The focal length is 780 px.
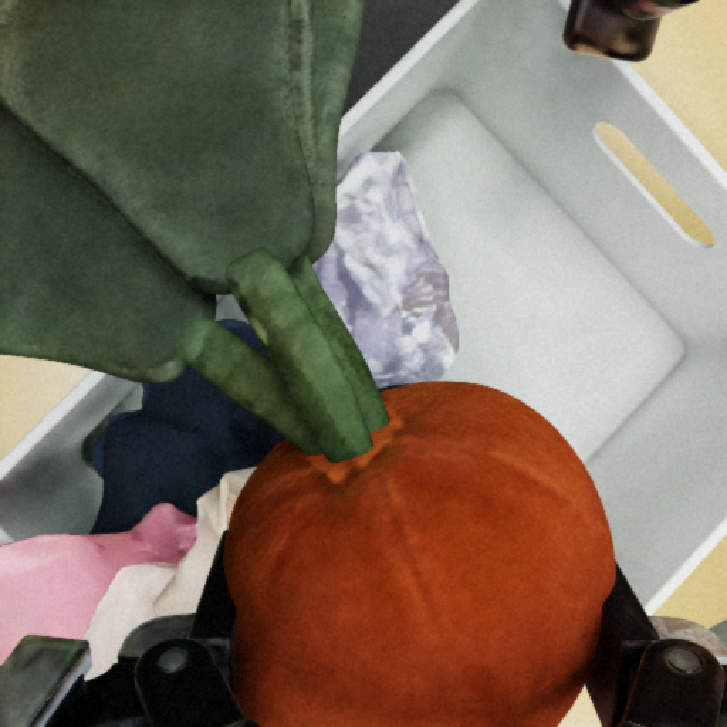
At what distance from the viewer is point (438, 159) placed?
0.545 m

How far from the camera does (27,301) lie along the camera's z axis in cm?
16.5

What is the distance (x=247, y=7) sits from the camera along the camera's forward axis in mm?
155

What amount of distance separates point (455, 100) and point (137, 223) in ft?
1.433

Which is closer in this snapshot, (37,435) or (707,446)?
(37,435)

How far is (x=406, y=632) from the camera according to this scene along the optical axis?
0.123 m

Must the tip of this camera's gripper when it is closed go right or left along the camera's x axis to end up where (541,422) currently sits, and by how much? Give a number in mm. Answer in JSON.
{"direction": "right", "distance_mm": 25}

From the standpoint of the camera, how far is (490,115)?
1.734 ft

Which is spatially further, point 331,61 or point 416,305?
point 416,305

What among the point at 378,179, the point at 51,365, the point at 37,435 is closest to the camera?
the point at 37,435

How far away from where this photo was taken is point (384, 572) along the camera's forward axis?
0.126 meters

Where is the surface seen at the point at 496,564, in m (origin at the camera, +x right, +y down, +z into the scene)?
(0.022, 0.033, 0.128)

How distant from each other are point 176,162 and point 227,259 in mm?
22

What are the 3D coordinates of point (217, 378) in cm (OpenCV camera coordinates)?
(-2.9, 0.3, 15.5)

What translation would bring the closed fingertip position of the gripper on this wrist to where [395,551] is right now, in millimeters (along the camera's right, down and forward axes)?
(-5, -12, -48)

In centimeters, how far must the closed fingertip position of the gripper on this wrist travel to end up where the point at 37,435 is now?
24.8

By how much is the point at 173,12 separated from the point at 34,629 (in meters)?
0.262

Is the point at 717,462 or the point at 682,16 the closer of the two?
the point at 717,462

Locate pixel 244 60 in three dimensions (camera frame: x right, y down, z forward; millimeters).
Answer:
(-23, -59, 152)

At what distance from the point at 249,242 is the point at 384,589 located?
0.067 metres

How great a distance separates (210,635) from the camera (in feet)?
0.434

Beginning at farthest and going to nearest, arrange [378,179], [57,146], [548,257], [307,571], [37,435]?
[548,257], [378,179], [37,435], [57,146], [307,571]

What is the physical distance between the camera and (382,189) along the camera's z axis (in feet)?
1.410

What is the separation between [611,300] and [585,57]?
0.208 metres

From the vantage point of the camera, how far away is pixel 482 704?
127 millimetres

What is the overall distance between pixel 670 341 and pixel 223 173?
0.497m

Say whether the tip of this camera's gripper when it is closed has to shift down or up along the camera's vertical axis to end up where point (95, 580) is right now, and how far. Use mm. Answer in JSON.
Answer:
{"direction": "down", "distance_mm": 49}
